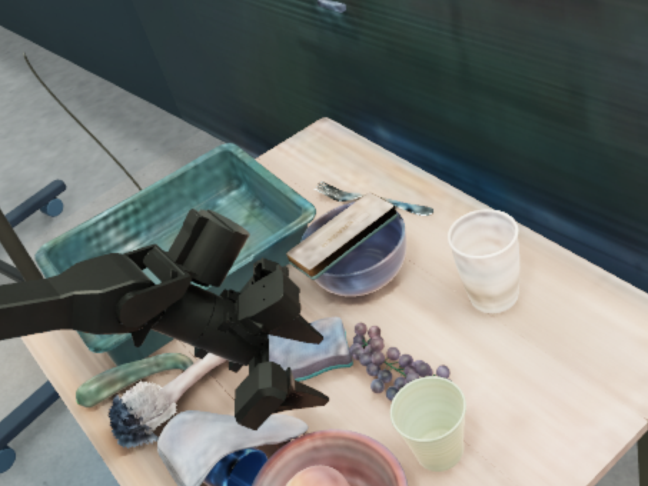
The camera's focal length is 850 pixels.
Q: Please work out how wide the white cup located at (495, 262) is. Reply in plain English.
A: 3.0 inches, roughly.
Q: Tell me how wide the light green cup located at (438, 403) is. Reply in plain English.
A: Somewhere near 2.9 inches.
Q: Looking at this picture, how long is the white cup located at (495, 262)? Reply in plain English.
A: It measures roughly 5.0 inches.
